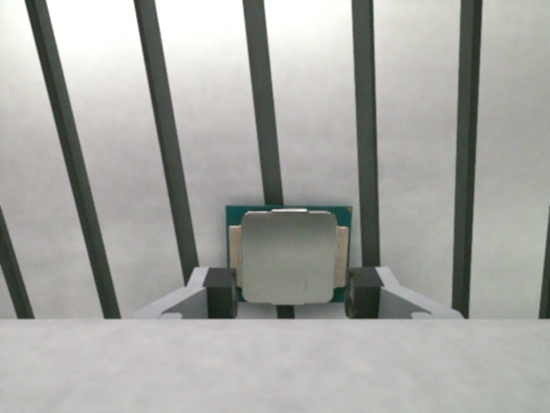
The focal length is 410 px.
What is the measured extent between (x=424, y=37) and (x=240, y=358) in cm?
13.6

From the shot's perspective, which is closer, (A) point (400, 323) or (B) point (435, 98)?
(A) point (400, 323)

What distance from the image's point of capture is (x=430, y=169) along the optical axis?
17.2cm

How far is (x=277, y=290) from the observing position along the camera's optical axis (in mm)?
182

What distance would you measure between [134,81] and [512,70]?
14.7 centimetres

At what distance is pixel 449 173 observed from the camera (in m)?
0.173

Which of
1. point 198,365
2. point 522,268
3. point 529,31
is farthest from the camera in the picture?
point 522,268

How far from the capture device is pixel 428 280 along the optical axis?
18.7cm

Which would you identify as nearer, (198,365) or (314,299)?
(198,365)

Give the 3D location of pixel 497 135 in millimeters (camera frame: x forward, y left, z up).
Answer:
(168, -90, 29)

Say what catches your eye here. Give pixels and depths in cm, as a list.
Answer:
- cpu (316, 256): 17.7 cm

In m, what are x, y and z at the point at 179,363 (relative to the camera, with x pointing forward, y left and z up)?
(0.081, 0.019, -0.031)

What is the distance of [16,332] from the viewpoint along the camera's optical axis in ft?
0.296

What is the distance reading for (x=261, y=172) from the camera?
0.177 metres

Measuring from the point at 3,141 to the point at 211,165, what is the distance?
0.085 m

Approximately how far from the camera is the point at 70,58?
16.0 centimetres

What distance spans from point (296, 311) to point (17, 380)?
0.426 ft

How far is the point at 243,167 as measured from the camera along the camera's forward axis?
172mm
